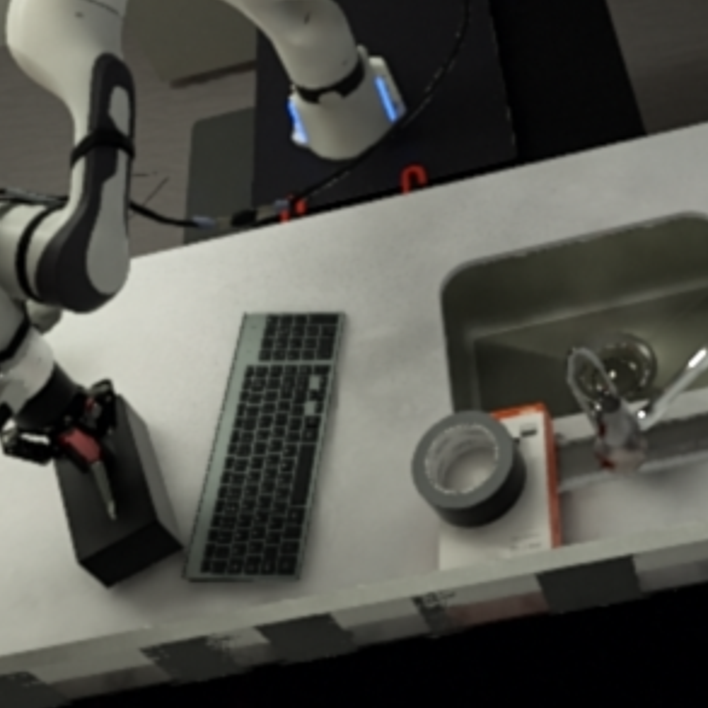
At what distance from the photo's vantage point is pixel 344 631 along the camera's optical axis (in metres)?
1.180

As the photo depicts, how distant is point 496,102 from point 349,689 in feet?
3.617

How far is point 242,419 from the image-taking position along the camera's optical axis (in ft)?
4.631

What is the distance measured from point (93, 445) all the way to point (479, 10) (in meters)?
1.004

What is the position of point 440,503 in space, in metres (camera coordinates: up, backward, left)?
(-0.154, -1.174, -0.092)

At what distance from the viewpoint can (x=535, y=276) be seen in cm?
150.0

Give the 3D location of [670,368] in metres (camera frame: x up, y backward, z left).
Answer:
(-0.019, -1.465, -0.421)

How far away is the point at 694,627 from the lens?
1971 mm

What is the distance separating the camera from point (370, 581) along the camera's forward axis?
125.7 centimetres

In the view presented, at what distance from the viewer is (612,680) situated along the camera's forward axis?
1967 millimetres

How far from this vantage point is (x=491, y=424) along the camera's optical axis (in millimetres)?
1200

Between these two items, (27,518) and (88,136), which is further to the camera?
(27,518)

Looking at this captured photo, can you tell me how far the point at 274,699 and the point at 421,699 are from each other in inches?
11.15

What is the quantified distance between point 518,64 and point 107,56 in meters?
0.880

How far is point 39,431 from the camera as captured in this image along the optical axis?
1.268 m
